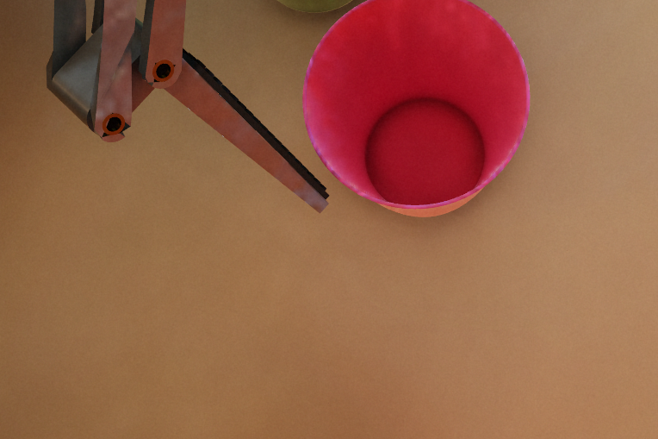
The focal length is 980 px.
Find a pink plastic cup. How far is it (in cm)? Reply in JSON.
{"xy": [396, 120], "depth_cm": 41.7}
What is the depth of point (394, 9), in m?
0.35
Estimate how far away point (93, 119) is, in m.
0.24
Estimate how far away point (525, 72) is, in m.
0.33
